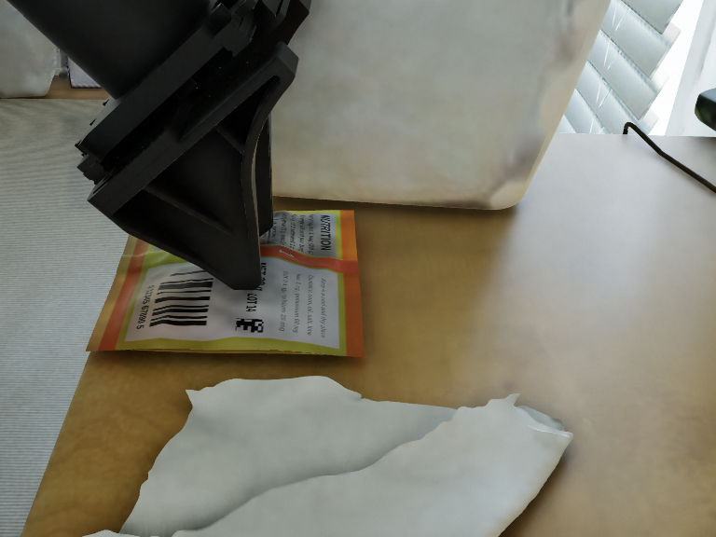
**Which one's further back, the point at (326, 15) or the point at (210, 23)?**
point at (326, 15)

**closest to cam between the point at (425, 280) and the point at (72, 36)?**
point at (72, 36)

**Give the 3D distance separating the point at (72, 36) and the point at (425, 280). In mm, please. Leave out the unit.**
202

**Which is more close to camera, the point at (469, 200) or the point at (113, 504)?**
point at (113, 504)

**The point at (258, 52) — depth? In mm, please. Leave out the unit.**
353

